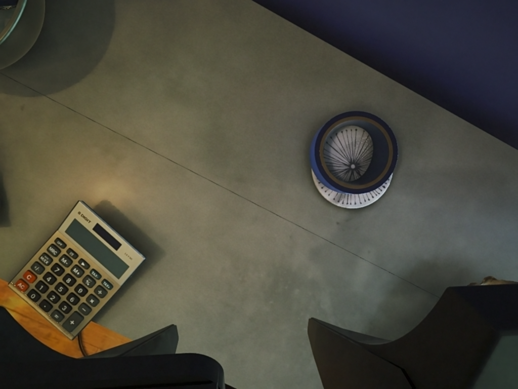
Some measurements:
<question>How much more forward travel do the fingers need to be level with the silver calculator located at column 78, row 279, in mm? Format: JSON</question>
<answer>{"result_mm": 144}</answer>
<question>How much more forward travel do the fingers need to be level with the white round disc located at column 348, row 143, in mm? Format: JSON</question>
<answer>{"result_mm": 212}</answer>
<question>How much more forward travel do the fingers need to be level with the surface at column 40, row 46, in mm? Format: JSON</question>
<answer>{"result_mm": 268}</answer>
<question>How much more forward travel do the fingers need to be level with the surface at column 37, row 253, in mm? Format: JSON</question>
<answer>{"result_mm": 158}</answer>
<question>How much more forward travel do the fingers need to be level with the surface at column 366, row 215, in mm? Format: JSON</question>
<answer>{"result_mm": 183}</answer>
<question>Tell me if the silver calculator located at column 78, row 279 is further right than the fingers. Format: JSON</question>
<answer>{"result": false}</answer>
